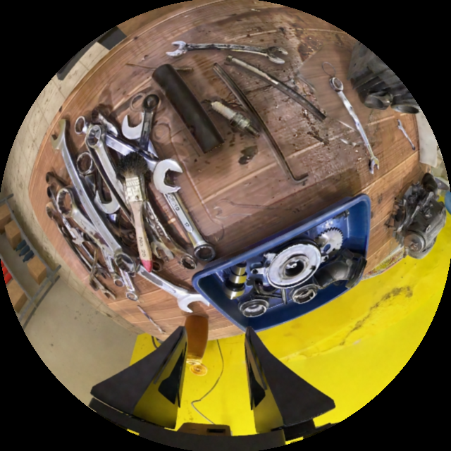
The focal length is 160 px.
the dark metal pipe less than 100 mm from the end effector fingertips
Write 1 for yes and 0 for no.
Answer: 0
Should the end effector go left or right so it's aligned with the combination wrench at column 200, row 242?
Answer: left
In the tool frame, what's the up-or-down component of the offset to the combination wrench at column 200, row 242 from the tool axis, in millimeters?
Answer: 31 mm up
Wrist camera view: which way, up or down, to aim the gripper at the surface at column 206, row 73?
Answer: up
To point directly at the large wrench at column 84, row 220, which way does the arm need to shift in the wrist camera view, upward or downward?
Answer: up
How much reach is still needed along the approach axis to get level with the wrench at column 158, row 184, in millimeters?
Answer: 82 mm
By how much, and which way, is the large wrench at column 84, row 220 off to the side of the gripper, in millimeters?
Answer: 196 mm to the left
